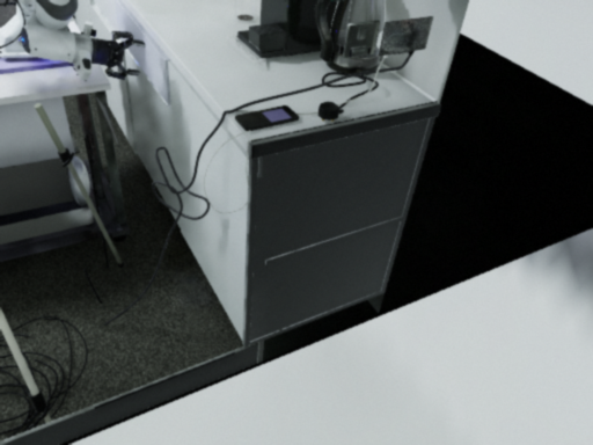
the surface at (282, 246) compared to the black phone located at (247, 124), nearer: the black phone located at (247, 124)
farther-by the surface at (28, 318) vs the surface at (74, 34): 1 foot
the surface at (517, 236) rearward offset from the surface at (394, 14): 3 feet
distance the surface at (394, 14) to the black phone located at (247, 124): 2 feet
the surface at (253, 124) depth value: 4 feet
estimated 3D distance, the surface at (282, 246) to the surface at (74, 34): 3 feet
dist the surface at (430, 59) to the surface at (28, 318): 5 feet
